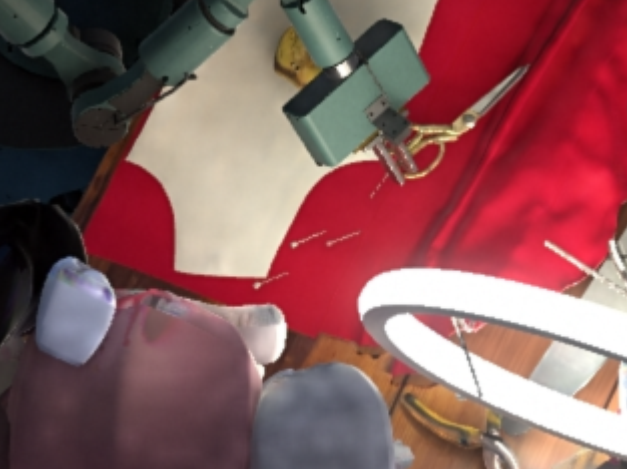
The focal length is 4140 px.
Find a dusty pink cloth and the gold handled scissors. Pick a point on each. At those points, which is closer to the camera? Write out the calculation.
Dusty pink cloth: at (185, 375), depth ~ 402.6 cm
Gold handled scissors: at (451, 133), depth ~ 445.6 cm
Comparison: 402.6 < 445.6
Answer: dusty pink cloth
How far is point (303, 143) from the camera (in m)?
4.361
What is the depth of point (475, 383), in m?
4.174
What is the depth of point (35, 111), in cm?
515.8
